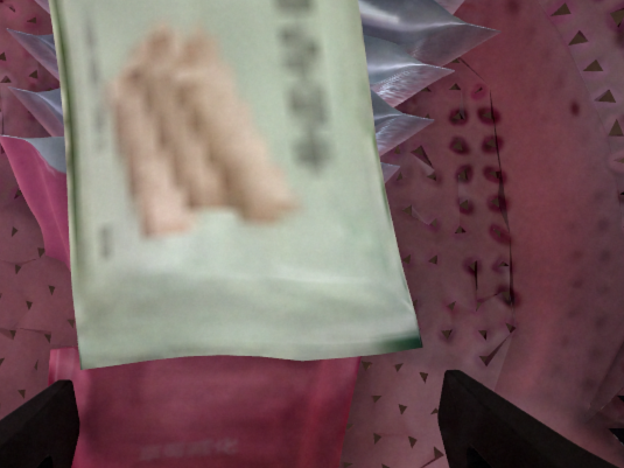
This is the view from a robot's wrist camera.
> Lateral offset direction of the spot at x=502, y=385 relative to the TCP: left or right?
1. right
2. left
1.
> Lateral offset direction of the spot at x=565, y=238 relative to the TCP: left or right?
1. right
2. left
1.
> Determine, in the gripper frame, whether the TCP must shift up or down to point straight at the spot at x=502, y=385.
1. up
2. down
2.
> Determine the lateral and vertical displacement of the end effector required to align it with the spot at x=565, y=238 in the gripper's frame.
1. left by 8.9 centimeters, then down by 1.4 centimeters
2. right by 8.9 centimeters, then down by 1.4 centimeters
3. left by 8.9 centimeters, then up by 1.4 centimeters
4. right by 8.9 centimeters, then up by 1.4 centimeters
4.
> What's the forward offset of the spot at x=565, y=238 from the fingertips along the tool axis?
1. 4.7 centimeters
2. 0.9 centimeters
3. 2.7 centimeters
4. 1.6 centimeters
1.
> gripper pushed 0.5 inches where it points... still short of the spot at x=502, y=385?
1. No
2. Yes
2.
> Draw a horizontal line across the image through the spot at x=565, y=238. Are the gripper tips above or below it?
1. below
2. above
1.
